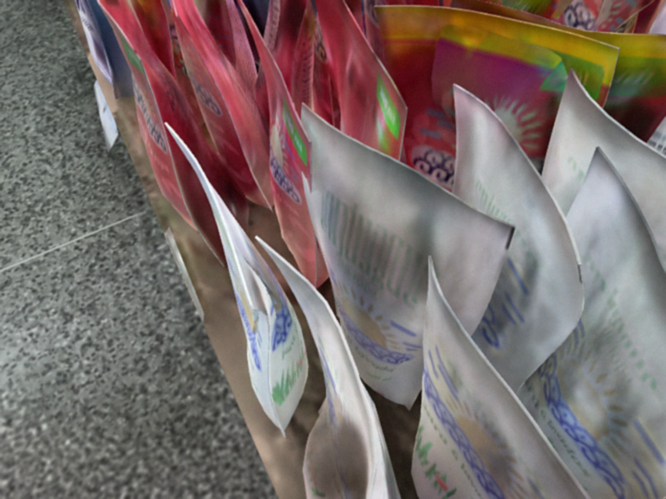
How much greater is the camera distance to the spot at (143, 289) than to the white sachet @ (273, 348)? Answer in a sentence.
The spot at (143, 289) is farther from the camera than the white sachet @ (273, 348) by 114.5 cm.
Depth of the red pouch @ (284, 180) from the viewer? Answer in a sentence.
The z-distance from the camera to the red pouch @ (284, 180) is 31.4 cm.
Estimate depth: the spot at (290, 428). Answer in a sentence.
Judging by eye, the spot at (290, 428) is 35.1 cm from the camera.
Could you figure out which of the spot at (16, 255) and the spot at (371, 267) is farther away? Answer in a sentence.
Depth comparison of the spot at (16, 255) and the spot at (371, 267): the farther is the spot at (16, 255).
